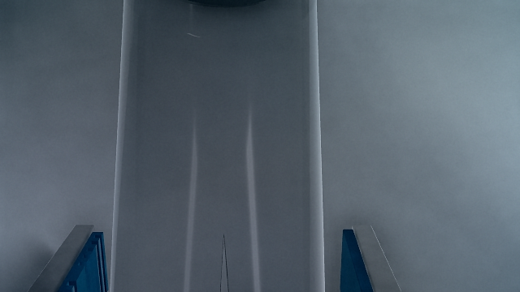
<question>The gripper should point straight at the spot at (45, 83). How far must it move in each in-plane direction (mm)? Say it as you would aloud.</question>
<answer>Left seventy millimetres, then up forty-three millimetres</answer>
<question>Find the gripper displacement, left-right and up-down in the camera view, that aligns it with the spot at (102, 135). Measure in mm. Say it as you would aloud.</question>
<answer>Left forty-seven millimetres, then up twenty-six millimetres</answer>
<question>Left or right: where is the spot at (388, 78) relative to the jaws?</question>
<answer>Right</answer>
<question>Compute the up-down displacement of the spot at (388, 78) from the gripper's pointing axis in the gripper frame. Measure in mm. Say it as you would aloud.</question>
<answer>Up forty-five millimetres</answer>
